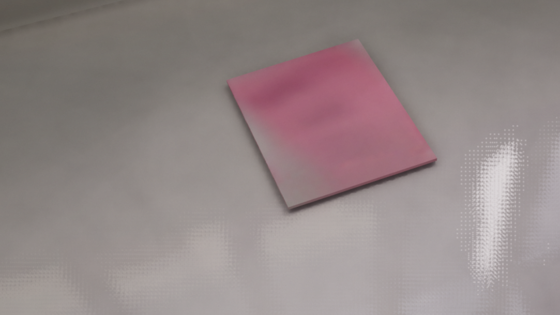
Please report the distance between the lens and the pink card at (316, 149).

217 millimetres

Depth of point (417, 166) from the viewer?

211 millimetres

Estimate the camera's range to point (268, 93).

230 millimetres

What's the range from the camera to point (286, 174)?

213 millimetres

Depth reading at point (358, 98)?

226 millimetres

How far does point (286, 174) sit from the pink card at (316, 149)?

12 millimetres

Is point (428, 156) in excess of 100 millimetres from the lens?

Yes

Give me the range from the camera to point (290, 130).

221 millimetres

